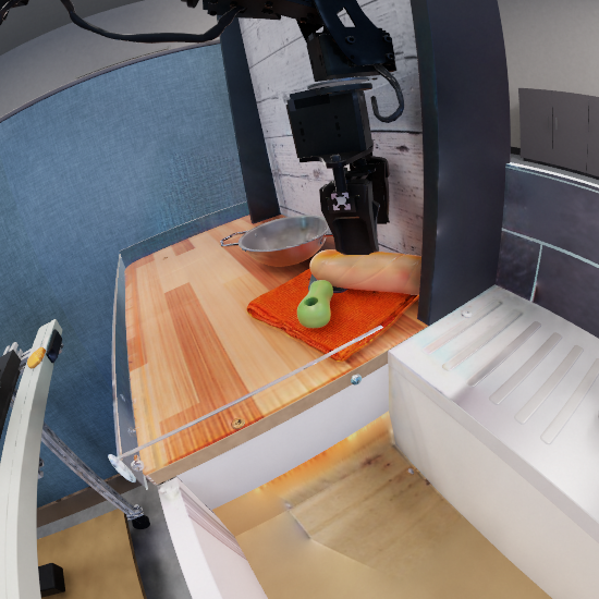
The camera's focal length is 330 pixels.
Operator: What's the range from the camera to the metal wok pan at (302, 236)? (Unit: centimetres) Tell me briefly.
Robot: That's 36.9 cm.
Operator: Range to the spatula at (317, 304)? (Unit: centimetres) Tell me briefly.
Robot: About 21.5 cm from the camera.
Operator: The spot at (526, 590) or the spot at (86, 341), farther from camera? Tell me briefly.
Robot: My answer is the spot at (86, 341).
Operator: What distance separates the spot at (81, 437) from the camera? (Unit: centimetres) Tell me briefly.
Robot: About 55.4 cm from the camera.
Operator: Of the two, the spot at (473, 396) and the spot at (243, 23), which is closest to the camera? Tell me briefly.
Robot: The spot at (473, 396) sits closer.
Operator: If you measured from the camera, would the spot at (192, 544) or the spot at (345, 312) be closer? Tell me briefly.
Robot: The spot at (192, 544) sits closer.
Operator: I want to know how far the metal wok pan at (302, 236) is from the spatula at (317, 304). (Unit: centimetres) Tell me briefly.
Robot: It comes to 17.1 cm.
